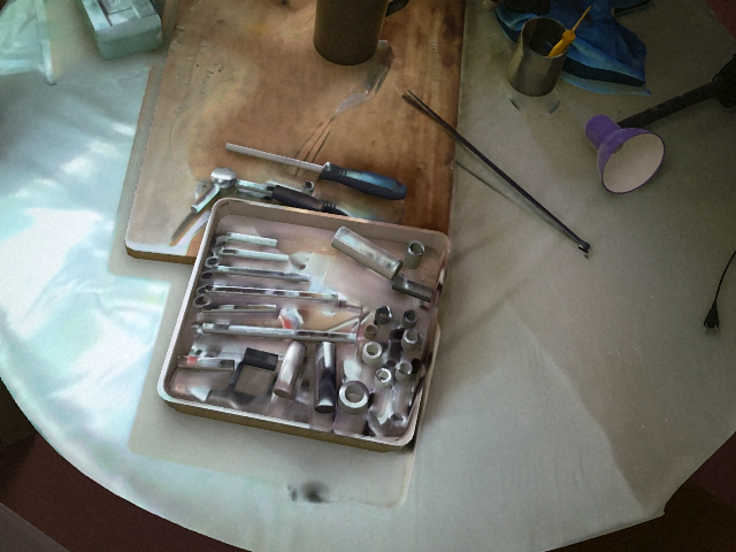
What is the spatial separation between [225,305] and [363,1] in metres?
0.475

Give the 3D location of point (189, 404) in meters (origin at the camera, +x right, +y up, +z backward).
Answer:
(-0.220, -0.158, -1.364)

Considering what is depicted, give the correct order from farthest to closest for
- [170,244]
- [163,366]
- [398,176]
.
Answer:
1. [398,176]
2. [170,244]
3. [163,366]

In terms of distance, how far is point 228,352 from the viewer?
141.3cm

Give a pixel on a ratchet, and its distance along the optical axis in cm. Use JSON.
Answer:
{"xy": [228, 183], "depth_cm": 152.2}

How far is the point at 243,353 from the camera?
1414 mm

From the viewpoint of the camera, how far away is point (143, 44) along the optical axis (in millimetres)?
1665

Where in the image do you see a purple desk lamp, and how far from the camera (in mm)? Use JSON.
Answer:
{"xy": [616, 158], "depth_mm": 1660}

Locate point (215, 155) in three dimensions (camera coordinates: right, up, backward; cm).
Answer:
(-21.6, 17.0, -156.9)

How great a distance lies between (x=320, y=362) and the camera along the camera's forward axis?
1.390 metres

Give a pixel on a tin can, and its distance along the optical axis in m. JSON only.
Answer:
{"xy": [536, 74], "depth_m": 1.679}

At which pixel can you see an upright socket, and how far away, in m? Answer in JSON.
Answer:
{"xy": [413, 246], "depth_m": 1.489}

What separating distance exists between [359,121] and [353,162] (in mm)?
76

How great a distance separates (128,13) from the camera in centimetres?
165.5

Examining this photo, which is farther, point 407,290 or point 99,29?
point 99,29

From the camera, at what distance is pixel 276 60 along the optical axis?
167.0cm

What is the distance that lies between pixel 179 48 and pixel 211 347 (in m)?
0.505

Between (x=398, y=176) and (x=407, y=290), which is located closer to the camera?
(x=407, y=290)

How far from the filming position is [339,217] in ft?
4.931

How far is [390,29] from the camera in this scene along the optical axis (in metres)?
1.727

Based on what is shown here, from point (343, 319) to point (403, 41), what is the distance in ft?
1.648
